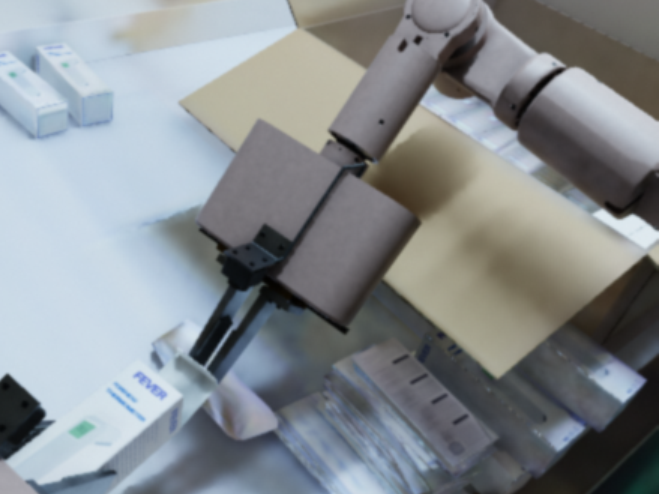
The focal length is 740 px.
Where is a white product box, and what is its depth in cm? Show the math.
Location: (134, 419)
Edge pixels: (91, 394), (143, 462)
Apparent size = √((143 - 91)² + (462 - 394)²) = 86 px
Physical size ≈ 6.0 cm
Distance = focal length × physical size / apparent size = 740 × 6.0 / 86 = 51.6 cm
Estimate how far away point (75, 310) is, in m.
0.755
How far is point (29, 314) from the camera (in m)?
0.739
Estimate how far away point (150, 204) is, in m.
0.902
